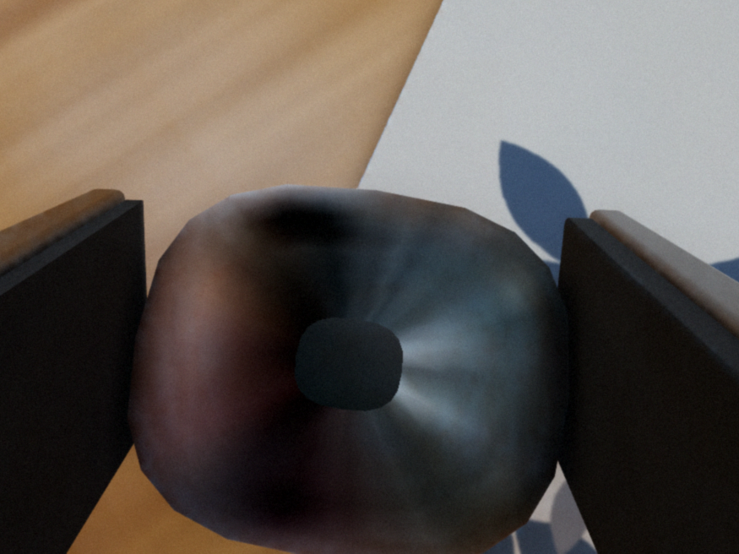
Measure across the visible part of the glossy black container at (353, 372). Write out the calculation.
Physical span ≈ 4.7 cm
Edges: (133, 358), (569, 387)
Apparent span = √((569 − 133)² + (387 − 358)²) = 437 px
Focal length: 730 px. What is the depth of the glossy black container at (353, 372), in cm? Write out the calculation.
Distance = focal length × physical span / apparent span = 730 × 4.7 / 437 = 7.9 cm
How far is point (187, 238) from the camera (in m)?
0.083
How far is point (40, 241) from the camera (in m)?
0.066
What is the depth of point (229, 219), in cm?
8.2
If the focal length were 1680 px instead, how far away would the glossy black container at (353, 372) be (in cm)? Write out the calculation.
Distance = focal length × physical span / apparent span = 1680 × 4.7 / 437 = 18.1 cm
